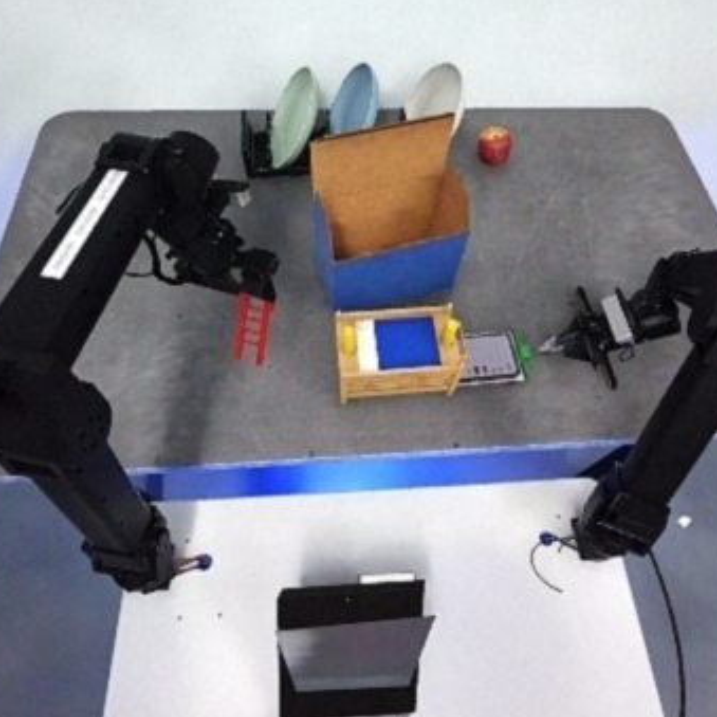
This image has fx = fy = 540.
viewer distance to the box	99.3 cm
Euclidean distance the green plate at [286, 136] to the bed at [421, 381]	58.9 cm
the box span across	23.6 cm
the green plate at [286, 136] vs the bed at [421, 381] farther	the green plate
